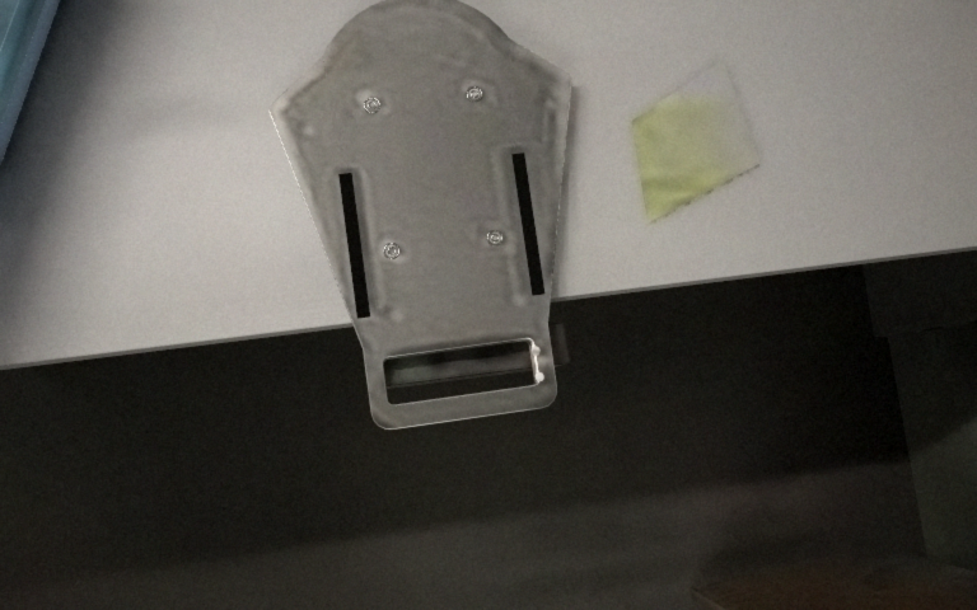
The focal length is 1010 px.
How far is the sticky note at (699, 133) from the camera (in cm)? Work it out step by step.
Actual span ≈ 8.3 cm
Opposite edges: (638, 166), (741, 111)
Apparent span = sqrt((741 - 638)^2 + (166 - 111)^2) = 117 px
Depth = focal length * actual span / apparent span = 1010 * 8.3 / 117 = 71.6 cm
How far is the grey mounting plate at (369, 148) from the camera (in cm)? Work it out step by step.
Actual span ≈ 16.1 cm
Opposite edges: (309, 214), (558, 214)
Apparent span = 558 - 309 = 249 px
Depth = focal length * actual span / apparent span = 1010 * 16.1 / 249 = 65.3 cm
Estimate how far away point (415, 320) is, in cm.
64.3
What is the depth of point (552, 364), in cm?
64.8
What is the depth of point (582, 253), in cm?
67.9
